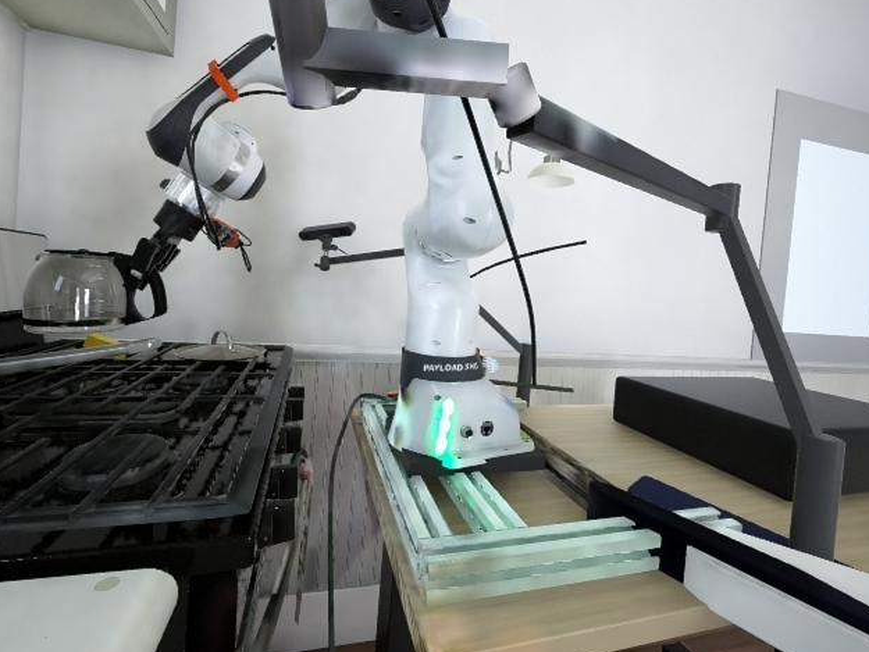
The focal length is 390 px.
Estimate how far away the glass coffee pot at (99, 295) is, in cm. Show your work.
Real span ≈ 13.4 cm
Edges: (95, 255), (95, 333)
Apparent span = 333 − 255 = 78 px
Depth = focal length × real span / apparent span = 390 × 13.4 / 78 = 67.0 cm
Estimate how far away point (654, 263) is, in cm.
144.8
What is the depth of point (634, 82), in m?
1.394
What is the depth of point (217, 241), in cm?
51.2
